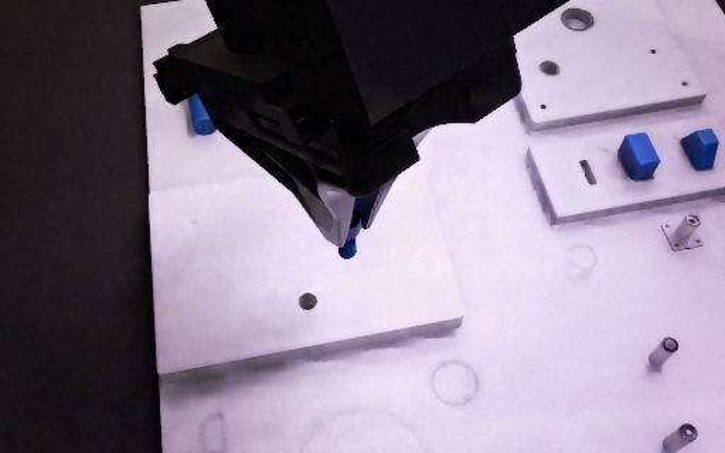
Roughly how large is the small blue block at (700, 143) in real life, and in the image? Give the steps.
Physical span ≈ 2.2 cm
Edge pixels: (694, 131), (712, 165)
Span in pixels = √((712 − 694)² + (165 − 131)²) = 38 px
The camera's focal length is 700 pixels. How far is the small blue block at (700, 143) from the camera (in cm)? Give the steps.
Depth = focal length × physical span / span in pixels = 700 × 2.2 / 38 = 40.5 cm
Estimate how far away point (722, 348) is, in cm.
35.0
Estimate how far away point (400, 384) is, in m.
0.34
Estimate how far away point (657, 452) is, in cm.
32.4
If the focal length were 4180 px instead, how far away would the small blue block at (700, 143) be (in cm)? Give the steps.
Depth = focal length × physical span / span in pixels = 4180 × 2.2 / 38 = 242.0 cm
